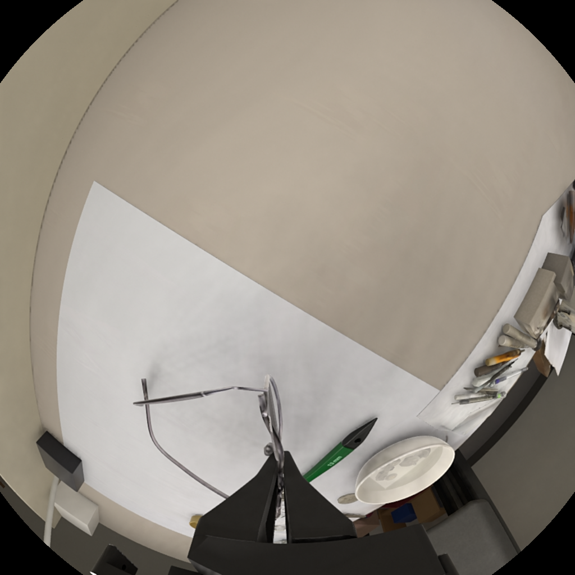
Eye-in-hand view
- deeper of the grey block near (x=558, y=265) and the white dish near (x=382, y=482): the white dish
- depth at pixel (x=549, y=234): 12.8 cm
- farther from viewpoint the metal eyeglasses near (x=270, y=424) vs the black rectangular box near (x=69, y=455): the black rectangular box
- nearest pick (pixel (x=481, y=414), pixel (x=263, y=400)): pixel (x=263, y=400)
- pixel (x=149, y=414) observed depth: 12.8 cm
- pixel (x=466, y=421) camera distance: 17.4 cm
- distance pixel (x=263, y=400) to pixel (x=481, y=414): 24.9 cm
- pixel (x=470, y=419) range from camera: 17.3 cm
